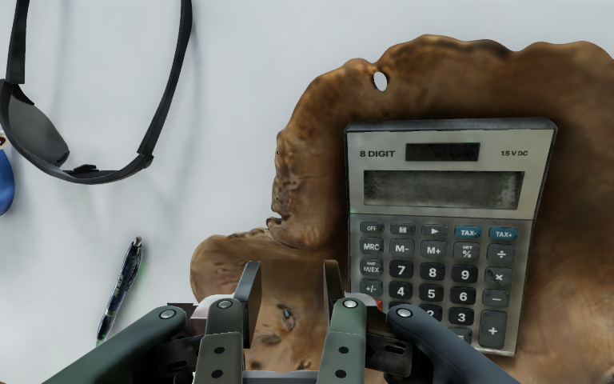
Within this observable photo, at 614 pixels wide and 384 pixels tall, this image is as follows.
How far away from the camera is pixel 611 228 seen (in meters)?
0.189

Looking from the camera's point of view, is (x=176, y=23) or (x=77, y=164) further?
(x=77, y=164)

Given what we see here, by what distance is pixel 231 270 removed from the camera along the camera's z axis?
9.86 inches

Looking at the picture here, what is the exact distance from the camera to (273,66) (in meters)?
0.243

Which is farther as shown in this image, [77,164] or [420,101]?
[77,164]

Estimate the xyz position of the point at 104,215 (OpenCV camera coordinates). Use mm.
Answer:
(-182, 21, 317)

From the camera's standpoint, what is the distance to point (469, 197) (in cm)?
19.3

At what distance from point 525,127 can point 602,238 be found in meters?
0.083

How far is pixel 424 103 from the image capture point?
0.184 metres

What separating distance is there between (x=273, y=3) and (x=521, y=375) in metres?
0.283

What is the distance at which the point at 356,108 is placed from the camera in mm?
190

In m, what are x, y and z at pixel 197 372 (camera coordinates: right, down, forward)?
(-0.028, 0.046, 0.091)

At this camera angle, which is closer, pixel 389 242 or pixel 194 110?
pixel 389 242

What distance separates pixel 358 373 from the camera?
90 millimetres

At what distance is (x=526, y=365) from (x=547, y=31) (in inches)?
7.73

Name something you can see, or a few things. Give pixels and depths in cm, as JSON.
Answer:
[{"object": "blue pen", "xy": [118, 298], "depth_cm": 32.4}, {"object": "black sunglasses", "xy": [21, 126], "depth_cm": 28.7}]

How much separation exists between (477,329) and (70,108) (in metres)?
0.350

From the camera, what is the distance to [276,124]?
0.253 meters
